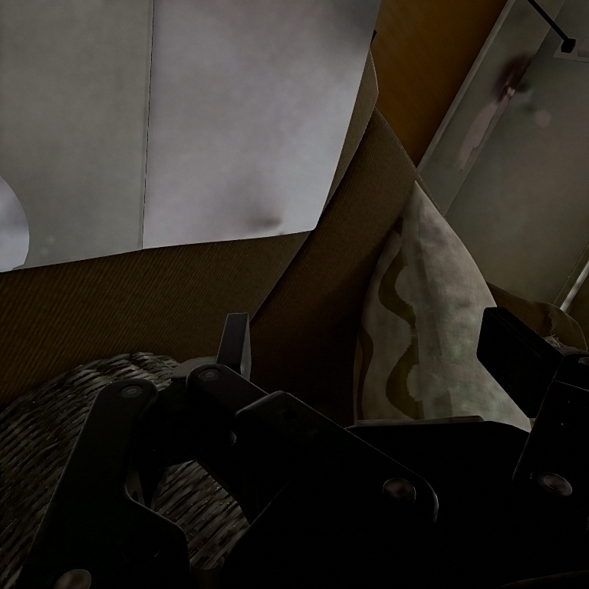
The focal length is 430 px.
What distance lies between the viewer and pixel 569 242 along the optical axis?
1217 millimetres

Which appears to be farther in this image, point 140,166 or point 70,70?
point 140,166

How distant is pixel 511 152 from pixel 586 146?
193 mm

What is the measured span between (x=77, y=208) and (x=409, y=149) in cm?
134.3

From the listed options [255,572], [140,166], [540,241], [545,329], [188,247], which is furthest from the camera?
[540,241]

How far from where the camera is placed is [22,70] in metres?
0.177

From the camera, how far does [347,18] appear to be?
0.896ft

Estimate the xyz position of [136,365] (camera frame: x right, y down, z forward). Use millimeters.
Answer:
(-111, 50, 301)

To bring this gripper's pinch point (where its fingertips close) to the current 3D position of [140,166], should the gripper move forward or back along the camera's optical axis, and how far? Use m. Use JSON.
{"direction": "forward", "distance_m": 0.065}

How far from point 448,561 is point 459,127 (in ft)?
5.223

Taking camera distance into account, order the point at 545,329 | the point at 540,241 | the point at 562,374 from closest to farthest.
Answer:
1. the point at 562,374
2. the point at 545,329
3. the point at 540,241

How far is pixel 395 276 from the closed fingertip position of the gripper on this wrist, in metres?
0.327

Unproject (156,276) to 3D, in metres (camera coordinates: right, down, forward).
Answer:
(-0.093, -0.012, 0.289)

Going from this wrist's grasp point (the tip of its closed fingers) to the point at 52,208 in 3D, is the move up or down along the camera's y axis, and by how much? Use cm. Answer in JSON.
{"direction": "up", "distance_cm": 5.2}

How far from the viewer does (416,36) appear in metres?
1.156

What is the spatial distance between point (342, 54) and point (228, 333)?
0.231m

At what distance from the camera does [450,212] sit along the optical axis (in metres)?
1.408

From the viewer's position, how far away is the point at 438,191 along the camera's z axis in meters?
1.441

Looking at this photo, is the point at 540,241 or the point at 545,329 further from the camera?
the point at 540,241

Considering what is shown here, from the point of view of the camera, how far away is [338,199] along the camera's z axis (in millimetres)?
429

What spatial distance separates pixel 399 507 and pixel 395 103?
132.2cm

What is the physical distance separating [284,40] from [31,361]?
242 mm

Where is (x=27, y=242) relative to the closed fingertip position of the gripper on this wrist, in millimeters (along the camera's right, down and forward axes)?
(-156, -35, 40)

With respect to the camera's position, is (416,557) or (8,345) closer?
(416,557)

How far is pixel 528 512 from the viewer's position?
0.069m

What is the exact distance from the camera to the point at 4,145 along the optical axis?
7.27 inches

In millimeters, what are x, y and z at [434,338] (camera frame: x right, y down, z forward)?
(142, 45, 439)
